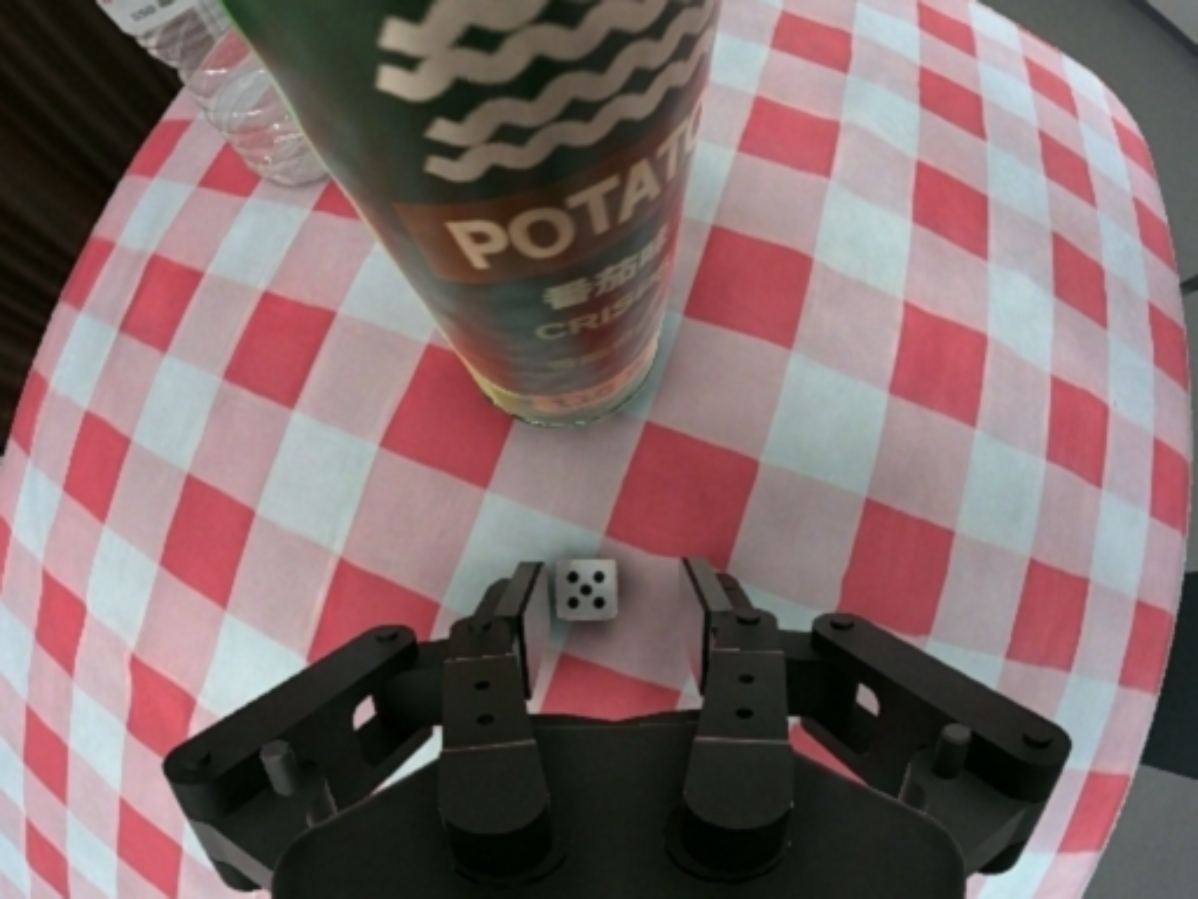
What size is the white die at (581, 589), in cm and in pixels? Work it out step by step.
True span ~ 1.7 cm
Edges: (556, 589), (617, 589)
Span in pixels = 617 - 556 = 61 px
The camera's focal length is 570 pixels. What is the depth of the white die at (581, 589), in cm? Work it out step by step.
Distance = focal length * true span / span in pixels = 570 * 1.7 / 61 = 15.9 cm
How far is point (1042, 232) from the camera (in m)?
0.200
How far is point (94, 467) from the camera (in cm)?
18.2
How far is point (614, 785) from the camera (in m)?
0.064
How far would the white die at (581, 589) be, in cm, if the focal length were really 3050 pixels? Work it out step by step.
Distance = focal length * true span / span in pixels = 3050 * 1.7 / 61 = 85.0 cm
